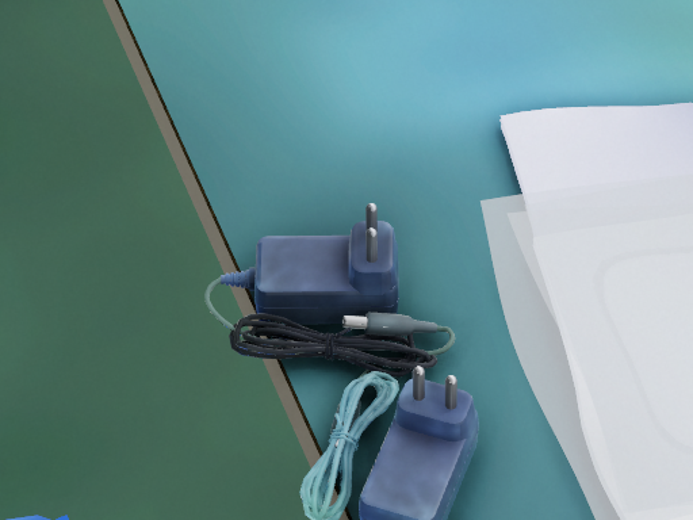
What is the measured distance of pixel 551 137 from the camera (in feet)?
3.926

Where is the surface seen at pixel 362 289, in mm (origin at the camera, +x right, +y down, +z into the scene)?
(7, 13, 1120)

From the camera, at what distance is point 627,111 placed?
1205 millimetres

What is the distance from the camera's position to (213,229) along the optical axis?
1.194m

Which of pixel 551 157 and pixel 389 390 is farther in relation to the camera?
pixel 551 157

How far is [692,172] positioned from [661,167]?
0.014 metres

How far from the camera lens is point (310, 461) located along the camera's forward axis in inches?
44.37

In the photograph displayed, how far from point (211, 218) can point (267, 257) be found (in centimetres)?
6.4

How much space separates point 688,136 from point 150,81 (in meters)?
0.257

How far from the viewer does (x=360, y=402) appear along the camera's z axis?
1107 millimetres

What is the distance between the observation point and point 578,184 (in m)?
1.178

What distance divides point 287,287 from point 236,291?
6.6 cm

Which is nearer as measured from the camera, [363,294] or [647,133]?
[363,294]

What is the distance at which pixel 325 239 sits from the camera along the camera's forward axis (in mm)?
1140

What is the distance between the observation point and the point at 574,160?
46.75 inches

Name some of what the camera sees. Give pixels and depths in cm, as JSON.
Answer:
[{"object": "power adapter", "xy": [351, 298], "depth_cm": 112.4}, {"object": "translucent bag", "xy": [529, 291], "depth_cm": 112.8}]

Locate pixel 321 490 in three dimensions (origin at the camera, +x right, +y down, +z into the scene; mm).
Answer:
(-10, 96, 1080)

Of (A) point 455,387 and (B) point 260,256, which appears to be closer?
(A) point 455,387
